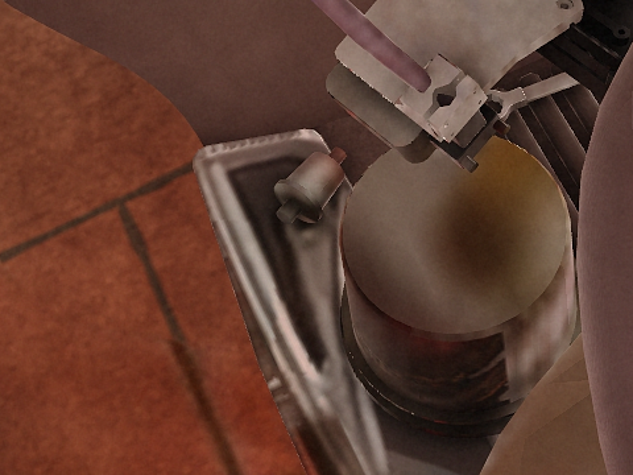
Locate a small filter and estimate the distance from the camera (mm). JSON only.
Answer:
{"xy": [305, 185], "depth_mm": 731}

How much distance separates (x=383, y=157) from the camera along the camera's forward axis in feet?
2.07

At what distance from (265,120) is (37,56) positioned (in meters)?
0.53

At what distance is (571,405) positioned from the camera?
363mm

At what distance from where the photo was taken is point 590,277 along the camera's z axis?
0.30 metres

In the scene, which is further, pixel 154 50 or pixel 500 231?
pixel 154 50

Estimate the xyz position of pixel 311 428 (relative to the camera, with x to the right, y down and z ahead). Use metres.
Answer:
(-0.002, 0.097, 0.706)

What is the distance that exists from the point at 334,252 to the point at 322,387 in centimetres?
7.5

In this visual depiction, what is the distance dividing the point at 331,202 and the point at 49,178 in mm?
502

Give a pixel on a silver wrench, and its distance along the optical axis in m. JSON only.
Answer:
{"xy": [566, 82], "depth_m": 0.757}

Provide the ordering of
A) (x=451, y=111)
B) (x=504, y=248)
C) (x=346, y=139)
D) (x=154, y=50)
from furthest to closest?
(x=346, y=139)
(x=154, y=50)
(x=504, y=248)
(x=451, y=111)

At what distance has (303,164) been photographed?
742mm

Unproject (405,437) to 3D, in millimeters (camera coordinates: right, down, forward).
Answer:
(45, 100, 698)

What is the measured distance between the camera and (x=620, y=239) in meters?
0.29

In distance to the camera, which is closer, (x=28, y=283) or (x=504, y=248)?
(x=504, y=248)

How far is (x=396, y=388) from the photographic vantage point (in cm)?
67.9

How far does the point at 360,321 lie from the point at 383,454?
89 millimetres

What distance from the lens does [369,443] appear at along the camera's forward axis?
699 millimetres

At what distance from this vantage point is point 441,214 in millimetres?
617
